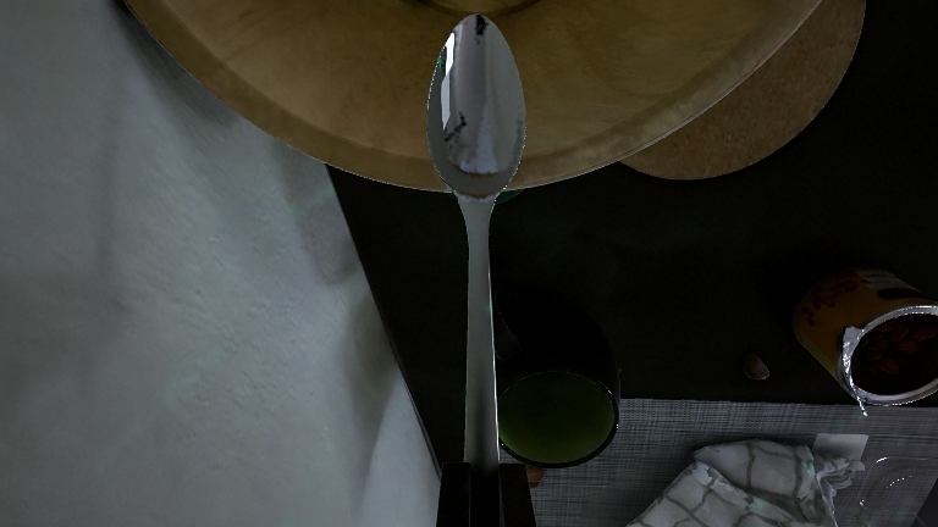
<question>need to line the fingers up with the food tub at pixel (844, 308), which way, left or right?</question>
<answer>right</answer>
<question>Advance the TCP 0.3 metres along its approach direction: would it remain short of the food tub at pixel (844, 308)? (yes/no)</question>
<answer>No</answer>
